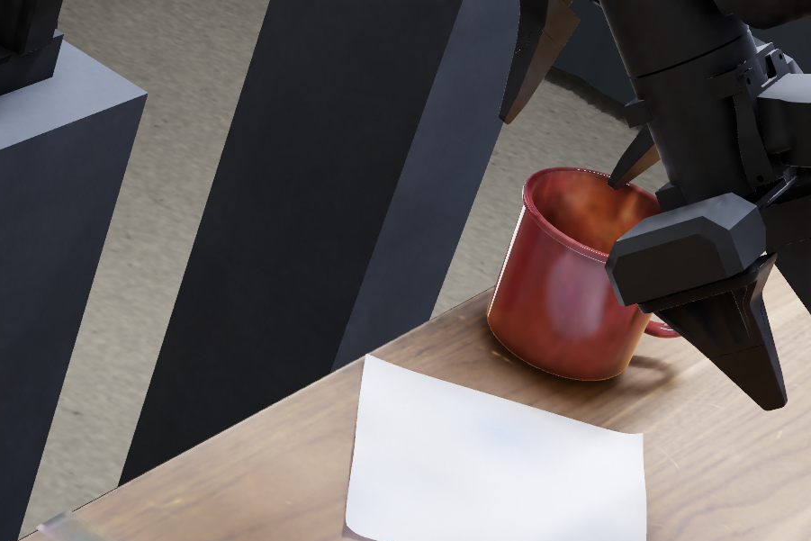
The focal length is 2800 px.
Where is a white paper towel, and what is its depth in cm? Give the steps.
Pixel: (423, 453)
Opposite edges: (355, 442), (646, 526)
Span in the image = sqrt((646 - 355)**2 + (526 - 442)**2) = 303 px
Actual span ~ 14.7 cm
Depth = focal length * actual span / span in the image = 2800 * 14.7 / 303 = 135.8 cm
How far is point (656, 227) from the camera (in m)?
1.193
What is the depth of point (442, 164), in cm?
200.3
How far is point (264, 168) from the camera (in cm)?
201.4
